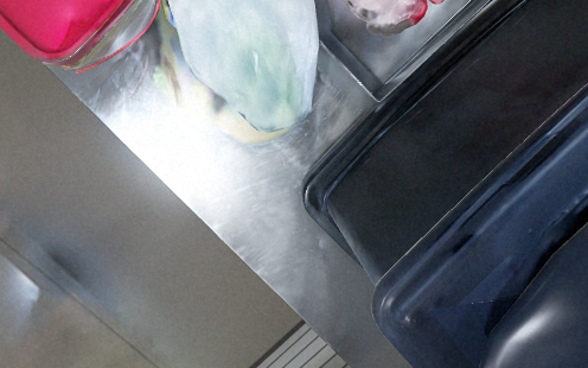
How far apart are the red lid at pixel <59, 10> and the translucent plastic tub at pixel <138, 12> in real space, point to point? Use a full sentence.
Answer:
Measured point to point, the red lid at pixel <59, 10> and the translucent plastic tub at pixel <138, 12> are 4 inches apart.
How far apart are the white plastic lettuce bag at pixel <269, 69> and point <44, 5> in real space, point to point? Use a full sentence.
Answer:
Measured point to point, the white plastic lettuce bag at pixel <269, 69> and point <44, 5> are 12 inches apart.
How far apart are point <548, 152> and point <374, 226> in real space, point to point? Use a full sentence.
Answer:
Measured point to point, point <548, 152> and point <374, 226> are 8 inches apart.
How far apart are point <350, 160> and point <338, 200> in real space, point to point? Use a full sentence.
Answer:
Measured point to point, point <350, 160> and point <338, 200> are 3 inches apart.
How far apart are point <464, 170> and point <515, 258> in real space, point to point? Use a full sentence.
Answer:
Measured point to point, point <464, 170> and point <515, 258> are 4 inches apart.
Check: the white plastic lettuce bag at pixel <269, 69> nearer than 10 inches to camera?
Answer:
No.
Point <374, 226> or point <515, 258>: which one is farther away from the camera? Use a full sentence.
Answer:
Of point <374, 226> and point <515, 258>, the more distant from the viewpoint is point <374, 226>.
How much distance separates the camera from the translucent plastic tub at pixel <138, 12>? Use a full sentence.
Answer:
As far as I can tell, the translucent plastic tub at pixel <138, 12> is 20 inches from the camera.
